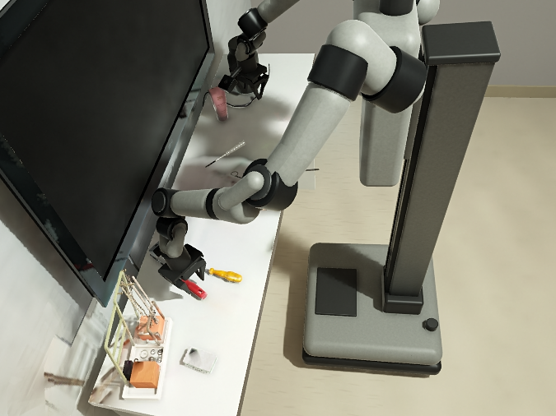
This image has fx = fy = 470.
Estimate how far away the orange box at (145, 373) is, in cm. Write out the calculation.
Physical size ~ 6.3 cm
Opposite edges: (131, 373), (158, 374)
Size in pixels = sqrt((158 - 131)**2 + (374 - 373)**2) = 27 px
Depth = focal length * physical size / size in pixels = 470 * 6.3 / 27 = 109.7 cm
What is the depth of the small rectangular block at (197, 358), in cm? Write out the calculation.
Physical size ~ 7.5 cm
Opposite edges: (185, 354), (214, 365)
Size in pixels = sqrt((214 - 185)**2 + (365 - 354)**2) = 31 px
Depth = focal length * physical size / size in pixels = 470 * 7.5 / 31 = 113.7 cm
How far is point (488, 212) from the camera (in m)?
2.081
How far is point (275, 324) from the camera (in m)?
1.933
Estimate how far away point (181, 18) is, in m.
1.347
